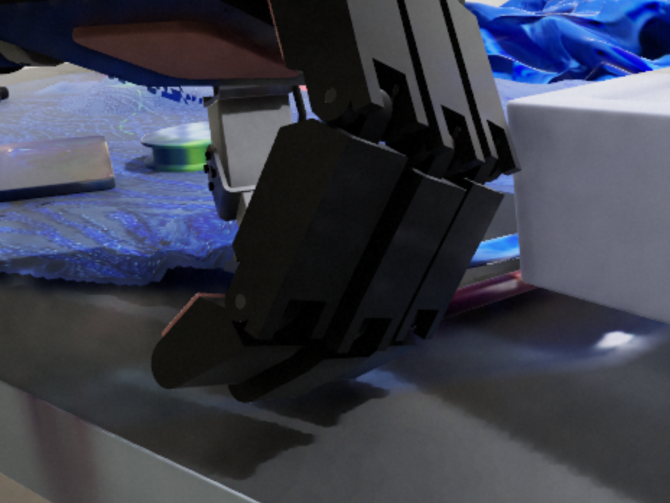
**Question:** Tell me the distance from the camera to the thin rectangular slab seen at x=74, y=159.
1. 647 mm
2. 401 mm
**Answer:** 1. 647 mm

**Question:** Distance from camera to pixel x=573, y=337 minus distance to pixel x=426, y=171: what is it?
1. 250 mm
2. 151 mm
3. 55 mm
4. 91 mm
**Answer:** 4. 91 mm

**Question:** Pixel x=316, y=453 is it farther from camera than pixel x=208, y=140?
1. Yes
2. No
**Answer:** 2. No

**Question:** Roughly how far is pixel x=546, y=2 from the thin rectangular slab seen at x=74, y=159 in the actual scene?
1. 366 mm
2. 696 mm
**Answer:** 2. 696 mm

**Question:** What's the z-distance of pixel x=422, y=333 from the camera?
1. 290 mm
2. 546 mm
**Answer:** 1. 290 mm

